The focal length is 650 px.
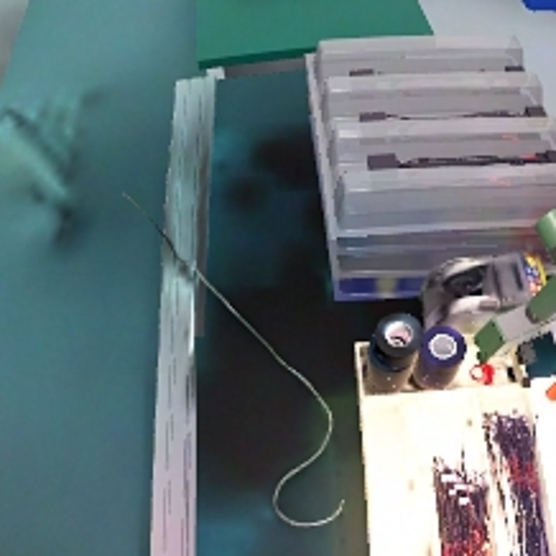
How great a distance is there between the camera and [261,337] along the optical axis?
1214 mm

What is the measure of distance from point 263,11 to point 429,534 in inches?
59.09

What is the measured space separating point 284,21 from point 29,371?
118.9 cm

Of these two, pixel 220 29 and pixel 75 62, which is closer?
pixel 220 29

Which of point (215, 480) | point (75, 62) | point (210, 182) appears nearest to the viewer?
point (215, 480)

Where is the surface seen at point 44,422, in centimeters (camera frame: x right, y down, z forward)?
(-50.6, 31.0, 133.4)

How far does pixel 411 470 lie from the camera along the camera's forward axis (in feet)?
3.42

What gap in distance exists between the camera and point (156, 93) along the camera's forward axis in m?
1.93

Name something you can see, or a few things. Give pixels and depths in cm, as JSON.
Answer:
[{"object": "translucent ridged tray", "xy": [383, 202], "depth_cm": 107.0}]

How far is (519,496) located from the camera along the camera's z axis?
3.205ft

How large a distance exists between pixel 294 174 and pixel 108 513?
82.4 centimetres

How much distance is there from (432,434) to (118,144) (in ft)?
4.00

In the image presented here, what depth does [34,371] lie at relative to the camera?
140.9cm

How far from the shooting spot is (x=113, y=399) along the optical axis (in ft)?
4.45

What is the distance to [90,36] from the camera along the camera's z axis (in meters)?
2.17

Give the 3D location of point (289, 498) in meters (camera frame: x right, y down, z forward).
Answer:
(0.023, 0.361, 1.036)

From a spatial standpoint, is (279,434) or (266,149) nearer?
(279,434)

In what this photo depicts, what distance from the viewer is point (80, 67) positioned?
206.2 cm
